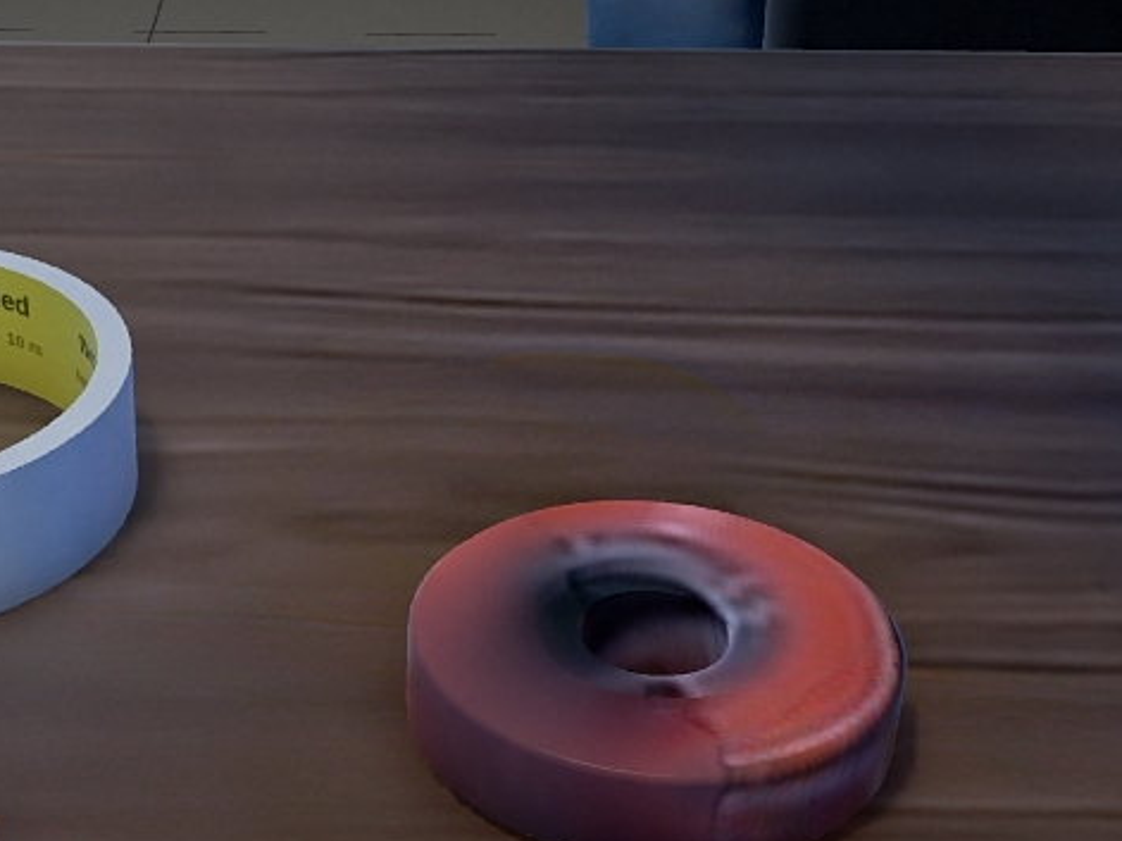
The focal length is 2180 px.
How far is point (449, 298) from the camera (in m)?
0.429
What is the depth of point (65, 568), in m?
0.343
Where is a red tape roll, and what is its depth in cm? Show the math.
Position in the image: (684, 756)
Edges: (407, 661), (899, 706)
Apparent size = √((899 − 407)² + (706 − 661)²) = 494 px
True size ≈ 6.6 cm
Depth = focal length × true size / apparent size = 2180 × 6.6 / 494 = 29.1 cm
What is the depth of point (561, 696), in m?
0.291
